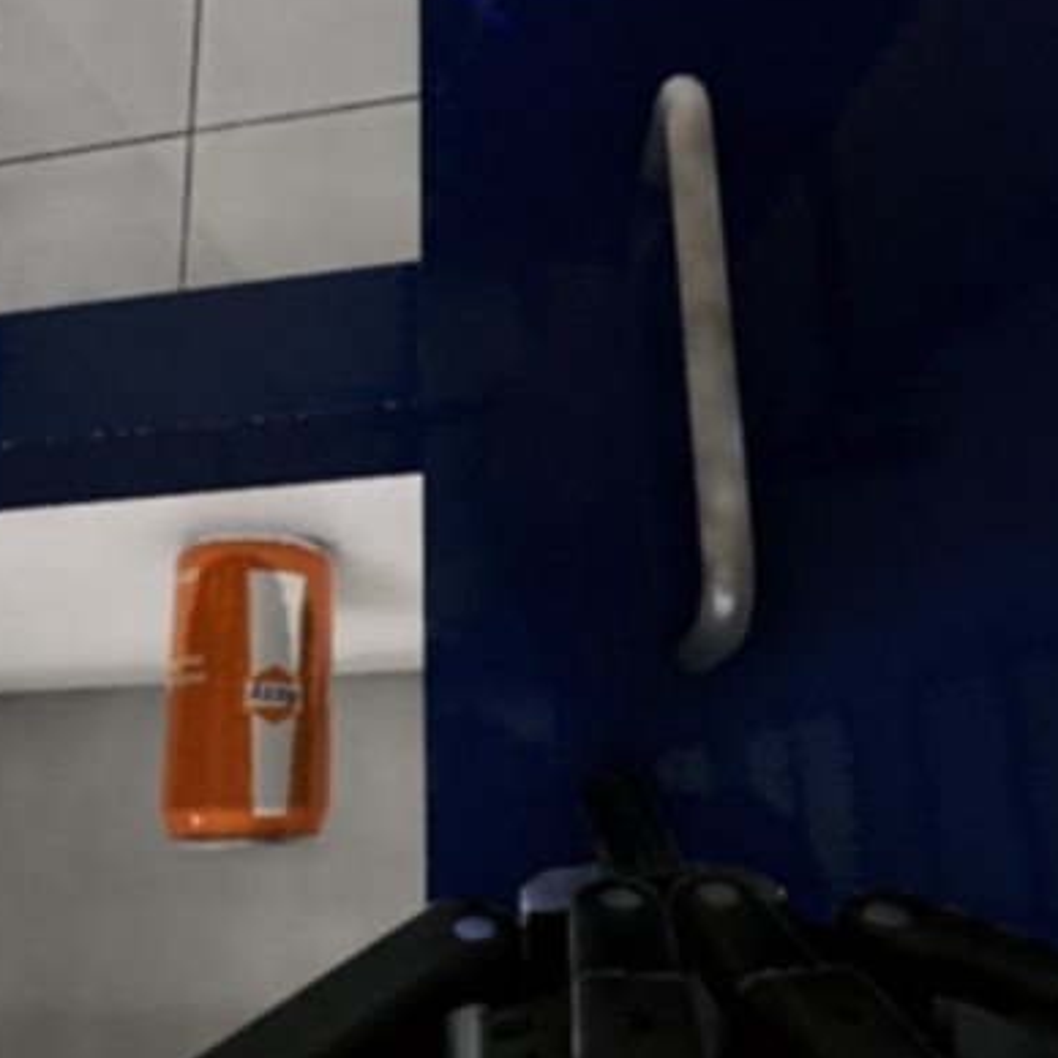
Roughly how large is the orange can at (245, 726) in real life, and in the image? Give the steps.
Real size ≈ 10.3 cm
Edge pixels: (244, 845), (249, 532)
Size in pixels = √((249 − 244)² + (845 − 532)²) = 313 px
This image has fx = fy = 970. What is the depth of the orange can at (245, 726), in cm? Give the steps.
Distance = focal length × real size / size in pixels = 970 × 10.3 / 313 = 31.9 cm
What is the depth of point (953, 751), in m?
0.172
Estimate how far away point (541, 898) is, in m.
0.130
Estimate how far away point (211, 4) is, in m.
0.799
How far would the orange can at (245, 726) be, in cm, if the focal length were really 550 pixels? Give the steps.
Distance = focal length × real size / size in pixels = 550 × 10.3 / 313 = 18.1 cm
